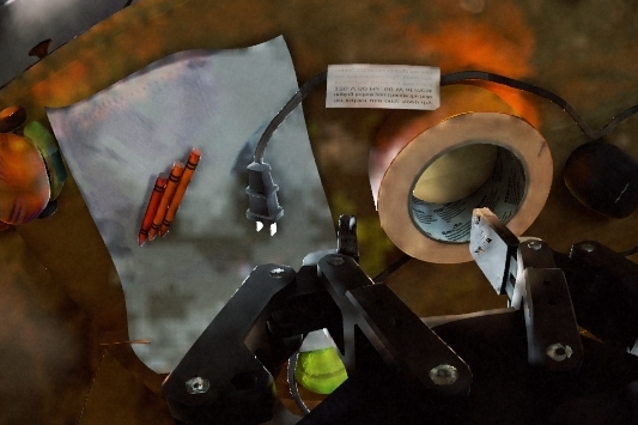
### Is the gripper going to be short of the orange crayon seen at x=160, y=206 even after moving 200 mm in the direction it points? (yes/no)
No

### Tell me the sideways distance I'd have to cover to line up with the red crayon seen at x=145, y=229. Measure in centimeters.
Around 19 cm left.

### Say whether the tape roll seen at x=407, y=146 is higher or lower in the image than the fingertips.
In the image, the tape roll seen at x=407, y=146 appears higher than the fingertips.

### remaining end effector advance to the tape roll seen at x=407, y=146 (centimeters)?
Approx. 6 cm.

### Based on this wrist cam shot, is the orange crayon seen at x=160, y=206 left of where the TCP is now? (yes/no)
Yes

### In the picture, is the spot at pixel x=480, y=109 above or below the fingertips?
In the picture, the spot at pixel x=480, y=109 is above the fingertips.

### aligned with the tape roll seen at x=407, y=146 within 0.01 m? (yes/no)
No

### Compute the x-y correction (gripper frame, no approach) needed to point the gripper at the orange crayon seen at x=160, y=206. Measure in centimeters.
The gripper should go 17 cm left and 3 cm down.

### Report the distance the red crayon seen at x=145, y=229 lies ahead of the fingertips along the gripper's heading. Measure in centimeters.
Roughly 12 cm ahead of the tips.

